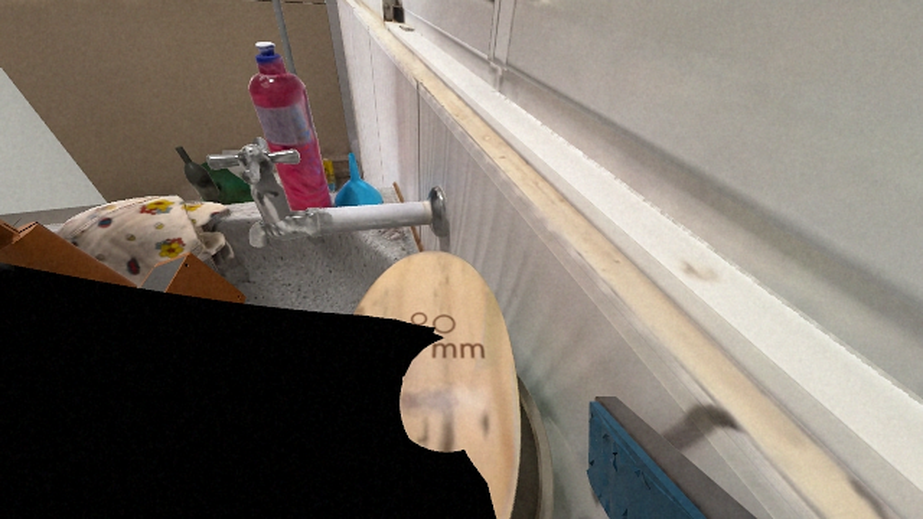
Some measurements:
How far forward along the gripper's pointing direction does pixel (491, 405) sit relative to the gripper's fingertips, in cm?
2.6 cm.
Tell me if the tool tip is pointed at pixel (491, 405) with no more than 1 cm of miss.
No.
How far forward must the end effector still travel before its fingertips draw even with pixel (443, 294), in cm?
6.3 cm.
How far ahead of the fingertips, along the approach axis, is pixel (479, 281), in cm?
7.1 cm.
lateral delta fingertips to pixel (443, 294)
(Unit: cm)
0.2 cm right.
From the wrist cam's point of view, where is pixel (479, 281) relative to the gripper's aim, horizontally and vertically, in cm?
1.9 cm right / 3.7 cm up.
